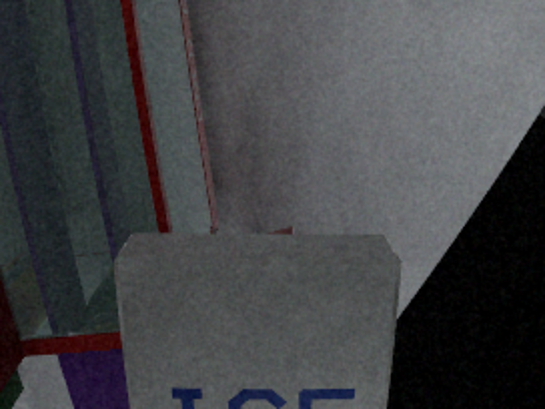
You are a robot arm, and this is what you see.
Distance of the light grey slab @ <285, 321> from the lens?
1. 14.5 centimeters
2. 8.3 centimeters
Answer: 1.
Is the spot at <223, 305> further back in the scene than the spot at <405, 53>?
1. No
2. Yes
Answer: 1.
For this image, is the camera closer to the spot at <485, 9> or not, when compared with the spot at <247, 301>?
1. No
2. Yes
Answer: 1.
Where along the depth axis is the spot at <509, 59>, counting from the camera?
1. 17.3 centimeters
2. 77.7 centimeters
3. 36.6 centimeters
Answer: 3.
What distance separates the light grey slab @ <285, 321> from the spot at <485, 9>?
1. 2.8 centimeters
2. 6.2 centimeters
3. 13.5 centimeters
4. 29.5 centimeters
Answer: 4.
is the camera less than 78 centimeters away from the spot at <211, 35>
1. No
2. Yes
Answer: 2.
